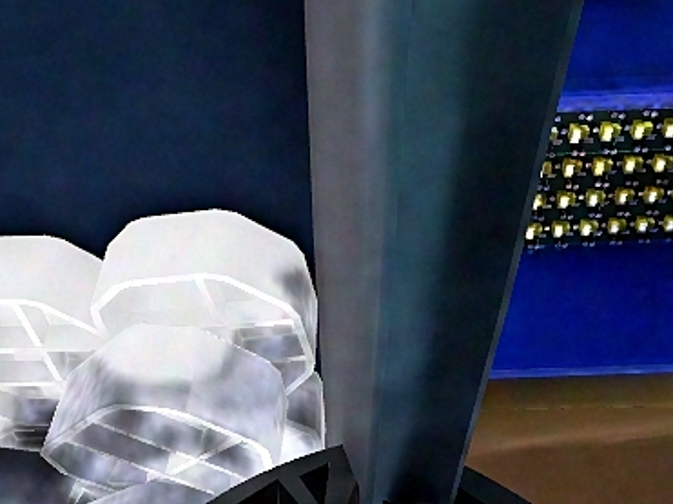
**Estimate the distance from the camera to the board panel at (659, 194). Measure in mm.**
1009 mm.

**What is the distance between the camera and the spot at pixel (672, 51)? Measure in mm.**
757 mm.

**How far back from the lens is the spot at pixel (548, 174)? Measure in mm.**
993 mm.

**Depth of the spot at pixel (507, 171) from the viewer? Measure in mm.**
50 mm.

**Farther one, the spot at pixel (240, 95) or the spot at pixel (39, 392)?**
The spot at pixel (39, 392).

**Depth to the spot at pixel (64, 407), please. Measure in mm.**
144 mm.

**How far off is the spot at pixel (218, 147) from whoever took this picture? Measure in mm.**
134 mm.

